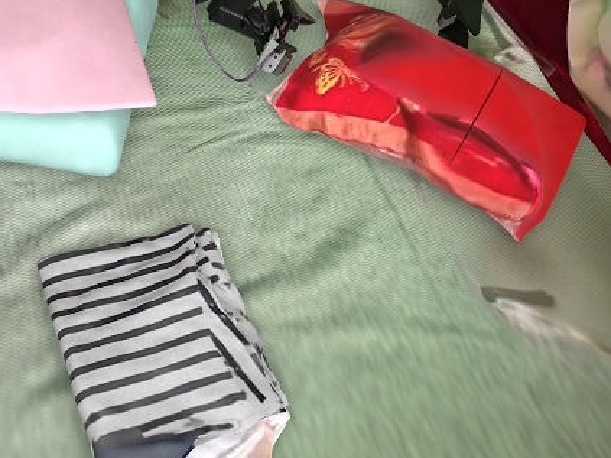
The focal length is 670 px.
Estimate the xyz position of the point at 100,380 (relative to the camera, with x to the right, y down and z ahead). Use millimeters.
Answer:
(-255, 188, 811)

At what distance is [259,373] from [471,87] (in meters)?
0.719

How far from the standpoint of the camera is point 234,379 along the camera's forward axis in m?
0.875

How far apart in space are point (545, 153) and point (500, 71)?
0.682ft

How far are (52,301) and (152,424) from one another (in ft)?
0.740

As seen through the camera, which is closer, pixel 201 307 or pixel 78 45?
pixel 201 307

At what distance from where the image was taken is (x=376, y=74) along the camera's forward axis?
1.287 meters

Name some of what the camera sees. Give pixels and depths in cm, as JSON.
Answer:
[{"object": "red pillow", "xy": [383, 91], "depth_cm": 126.5}, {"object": "grey striped shirt", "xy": [148, 409], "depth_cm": 81.7}]

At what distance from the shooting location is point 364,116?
1247mm

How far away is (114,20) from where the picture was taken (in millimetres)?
1103

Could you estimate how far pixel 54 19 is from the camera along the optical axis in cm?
102.6

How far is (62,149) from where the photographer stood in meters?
0.993

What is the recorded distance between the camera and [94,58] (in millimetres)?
1022

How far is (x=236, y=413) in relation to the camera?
84.9 cm

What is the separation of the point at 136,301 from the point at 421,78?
70.3 cm

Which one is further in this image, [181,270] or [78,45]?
[78,45]

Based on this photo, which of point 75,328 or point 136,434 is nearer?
point 136,434

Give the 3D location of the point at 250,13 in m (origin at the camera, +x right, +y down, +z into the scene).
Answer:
(-0.097, -0.374, 1.188)
